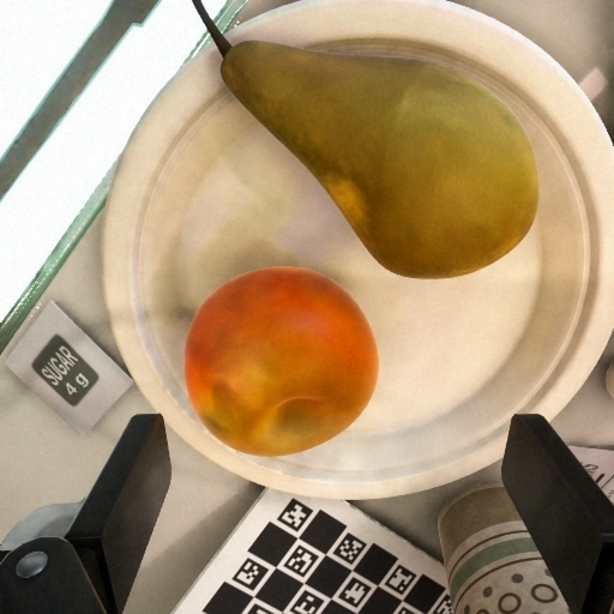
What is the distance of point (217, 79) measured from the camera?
0.163 metres

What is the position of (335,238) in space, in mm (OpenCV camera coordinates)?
(12, -30, 203)

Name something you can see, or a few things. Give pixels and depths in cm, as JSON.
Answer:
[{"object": "round fruit", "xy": [274, 362], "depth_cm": 14.6}, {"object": "green fruit", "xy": [411, 139], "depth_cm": 13.6}, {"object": "sugar packet", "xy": [68, 355], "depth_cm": 21.9}]

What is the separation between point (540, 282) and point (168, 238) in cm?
16.6

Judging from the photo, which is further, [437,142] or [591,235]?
[591,235]

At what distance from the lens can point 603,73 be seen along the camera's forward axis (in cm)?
18.0

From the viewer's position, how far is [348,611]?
10.48 inches

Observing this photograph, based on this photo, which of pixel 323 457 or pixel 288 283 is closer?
pixel 288 283

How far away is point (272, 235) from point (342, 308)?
0.059 m

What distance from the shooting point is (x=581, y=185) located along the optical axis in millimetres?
180

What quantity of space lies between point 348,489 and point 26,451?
0.566 feet

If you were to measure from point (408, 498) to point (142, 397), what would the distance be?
0.516ft

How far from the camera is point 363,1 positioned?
154 mm

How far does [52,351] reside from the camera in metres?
0.219

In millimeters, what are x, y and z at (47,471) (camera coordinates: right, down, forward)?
(-142, 90, 254)

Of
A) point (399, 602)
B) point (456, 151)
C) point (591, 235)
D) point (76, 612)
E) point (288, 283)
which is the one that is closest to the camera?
point (76, 612)

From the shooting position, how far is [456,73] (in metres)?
0.142

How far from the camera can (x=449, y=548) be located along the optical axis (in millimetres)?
241
